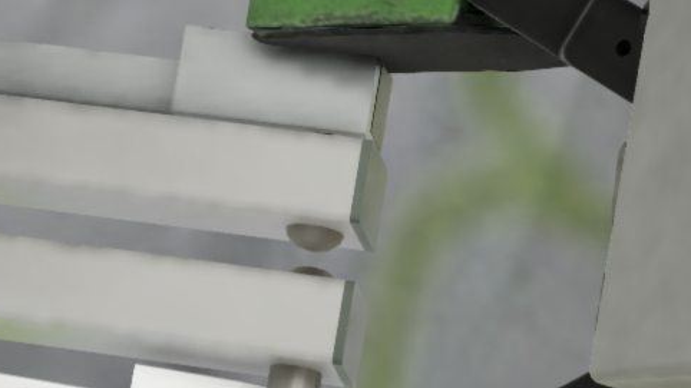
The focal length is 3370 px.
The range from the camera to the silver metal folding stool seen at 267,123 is 508 mm.
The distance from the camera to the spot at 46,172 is 505 mm.
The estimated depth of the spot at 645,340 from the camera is 343 mm.
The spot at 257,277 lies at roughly 501 mm from the camera.
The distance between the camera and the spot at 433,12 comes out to 489 mm.
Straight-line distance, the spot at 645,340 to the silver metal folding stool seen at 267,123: 172 mm.
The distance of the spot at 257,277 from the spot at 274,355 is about 12 mm.
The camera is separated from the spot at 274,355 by 498 mm.
